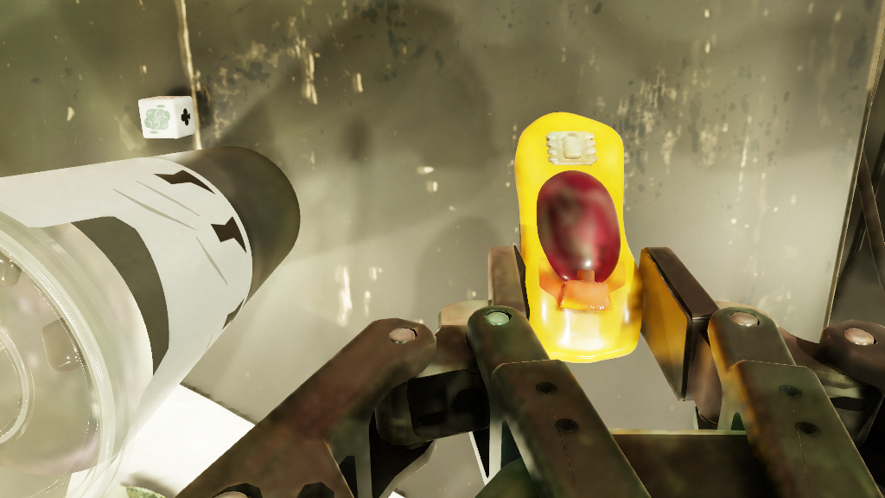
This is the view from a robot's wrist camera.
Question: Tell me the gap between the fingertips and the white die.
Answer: 189 mm.

